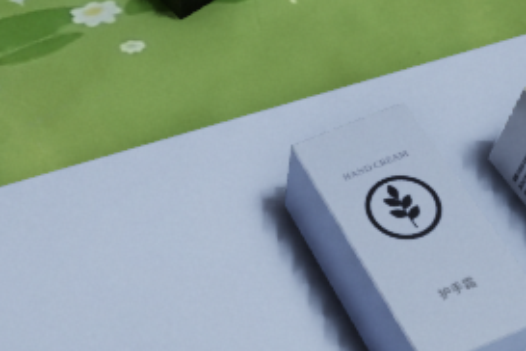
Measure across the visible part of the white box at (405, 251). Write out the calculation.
True span ≈ 5.1 cm
Endpoints: (335, 292), (479, 209)
Span in the image = √((479 − 335)² + (292 − 209)²) = 166 px
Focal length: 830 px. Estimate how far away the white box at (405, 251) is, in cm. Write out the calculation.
Depth = focal length × true span ÷ span in the image = 830 × 5.1 ÷ 166 = 25.5 cm
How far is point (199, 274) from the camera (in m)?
0.281
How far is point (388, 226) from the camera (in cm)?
24.5
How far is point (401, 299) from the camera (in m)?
0.234
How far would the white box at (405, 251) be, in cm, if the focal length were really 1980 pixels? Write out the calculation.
Depth = focal length × true span ÷ span in the image = 1980 × 5.1 ÷ 166 = 60.8 cm
